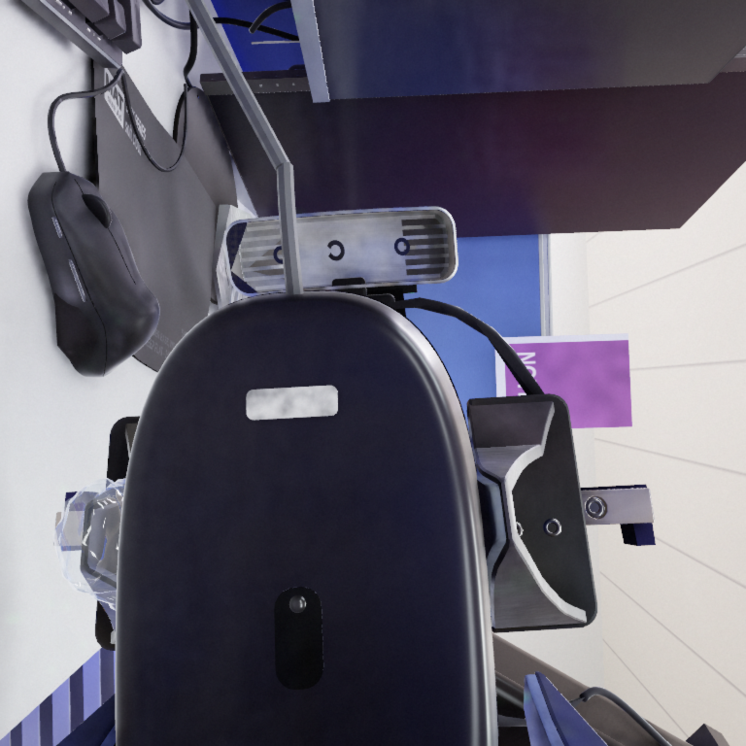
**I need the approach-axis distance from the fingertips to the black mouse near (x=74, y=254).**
23.1 centimeters.

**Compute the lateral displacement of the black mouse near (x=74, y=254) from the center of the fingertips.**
15.2 centimeters to the left.

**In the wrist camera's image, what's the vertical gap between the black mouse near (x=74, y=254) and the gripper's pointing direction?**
5.0 centimeters up.

